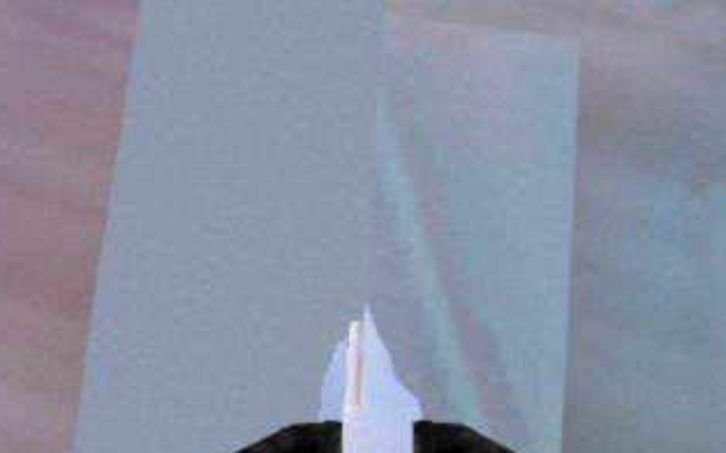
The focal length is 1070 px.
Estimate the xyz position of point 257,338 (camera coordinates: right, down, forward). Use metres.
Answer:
(-0.012, 0.013, 0.127)

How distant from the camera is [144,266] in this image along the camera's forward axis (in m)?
0.149

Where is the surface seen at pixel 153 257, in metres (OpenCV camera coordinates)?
(-0.028, 0.004, 0.148)

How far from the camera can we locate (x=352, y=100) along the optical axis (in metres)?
0.118

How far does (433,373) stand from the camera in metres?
0.155

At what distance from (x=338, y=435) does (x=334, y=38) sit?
1.94 inches

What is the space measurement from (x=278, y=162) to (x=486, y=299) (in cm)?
4.5

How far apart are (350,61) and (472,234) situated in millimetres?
48

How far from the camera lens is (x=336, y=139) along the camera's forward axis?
0.119 m

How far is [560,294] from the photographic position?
0.157 m

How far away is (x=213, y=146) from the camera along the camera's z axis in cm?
14.1

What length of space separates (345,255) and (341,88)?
1.9 centimetres

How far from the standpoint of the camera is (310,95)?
0.125 meters

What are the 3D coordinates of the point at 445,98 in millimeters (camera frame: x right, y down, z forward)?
(13, -20, 165)

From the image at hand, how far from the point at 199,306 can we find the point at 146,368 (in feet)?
0.045

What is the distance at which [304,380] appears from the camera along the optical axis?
121 mm

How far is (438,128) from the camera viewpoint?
16.4 centimetres
